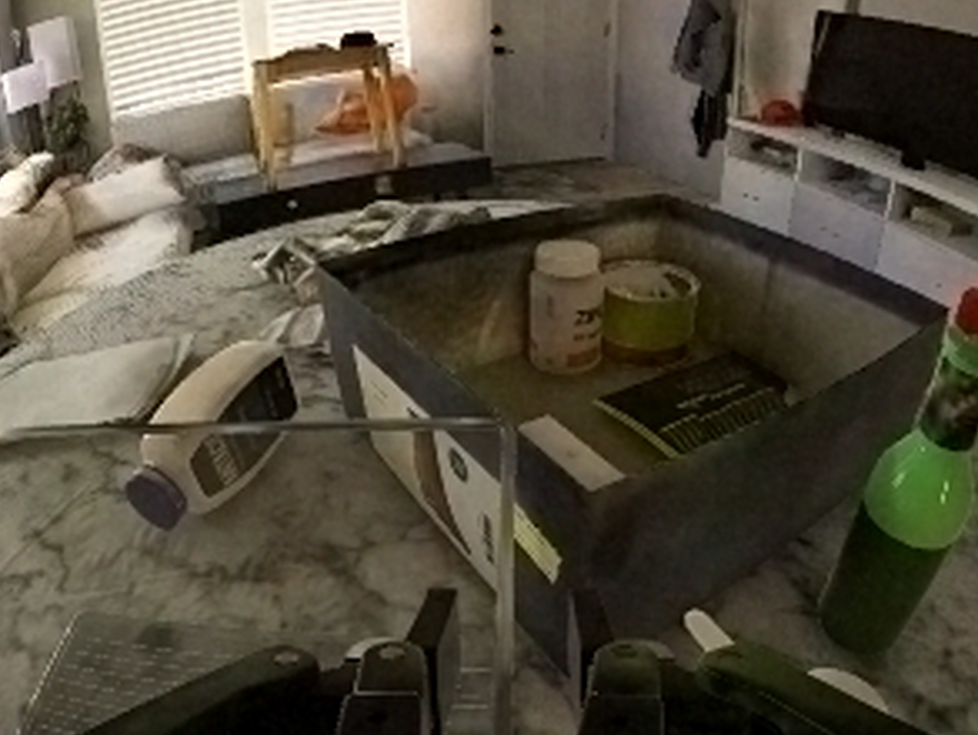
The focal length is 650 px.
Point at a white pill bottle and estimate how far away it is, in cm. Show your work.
Pixel: (562, 309)
Edges: (530, 320), (600, 320)
Size in the image = 600 - 530 = 70 px
True size ≈ 5.2 cm
Distance = focal length * true size / size in the image = 650 * 5.2 / 70 = 48.3 cm
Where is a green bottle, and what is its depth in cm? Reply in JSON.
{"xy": [866, 586], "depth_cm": 26.1}
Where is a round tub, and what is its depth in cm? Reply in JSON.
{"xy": [659, 305], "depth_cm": 46.5}
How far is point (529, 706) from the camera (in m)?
0.27
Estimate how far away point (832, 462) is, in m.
0.32
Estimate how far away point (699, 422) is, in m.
0.42
